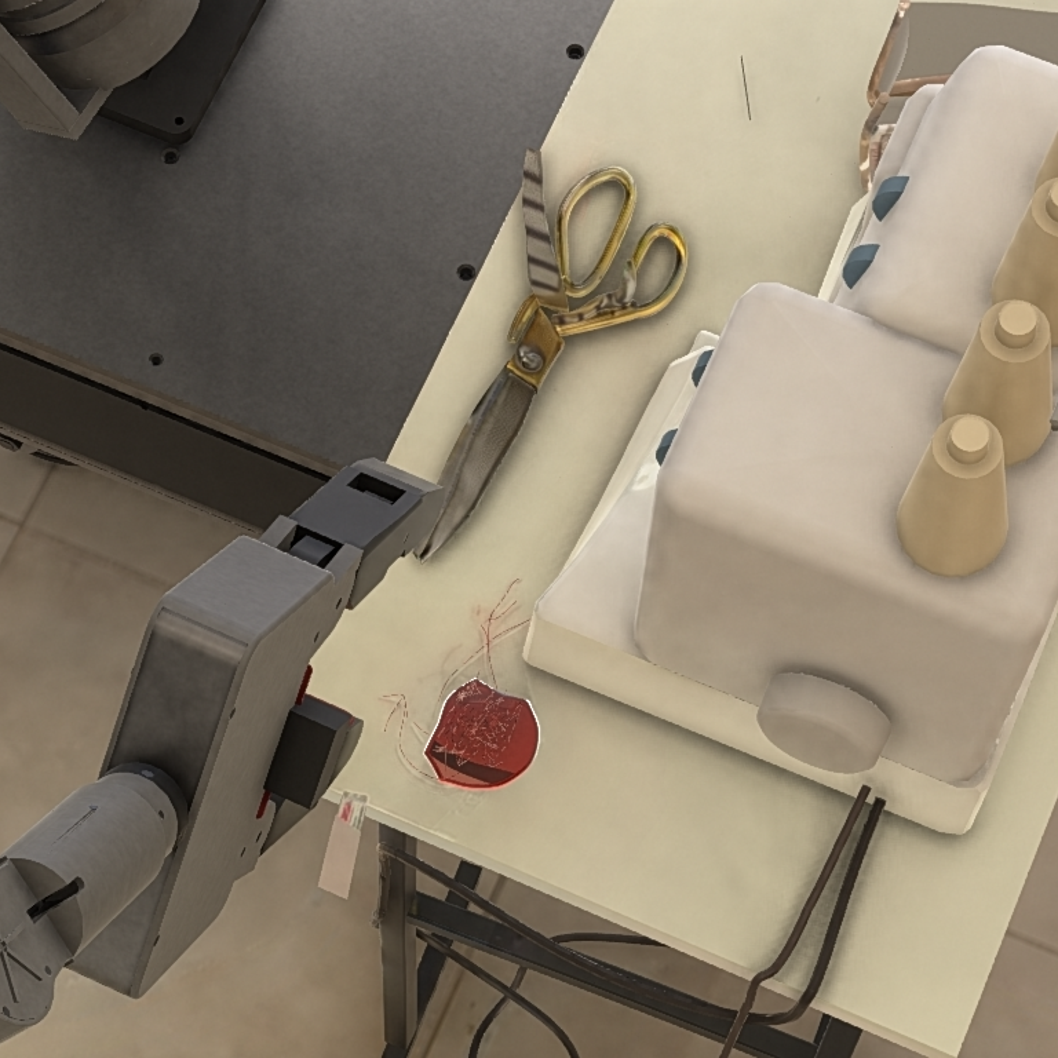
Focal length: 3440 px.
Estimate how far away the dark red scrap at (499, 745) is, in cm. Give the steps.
Actual size ≈ 5.3 cm
Edges: (438, 720), (532, 760)
Size in the image = √((532 − 438)² + (760 − 720)²) = 102 px
Distance = focal length × actual size / size in the image = 3440 × 5.3 / 102 = 178.7 cm
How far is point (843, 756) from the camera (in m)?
1.657
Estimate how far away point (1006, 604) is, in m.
1.527
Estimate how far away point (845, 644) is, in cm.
160.6
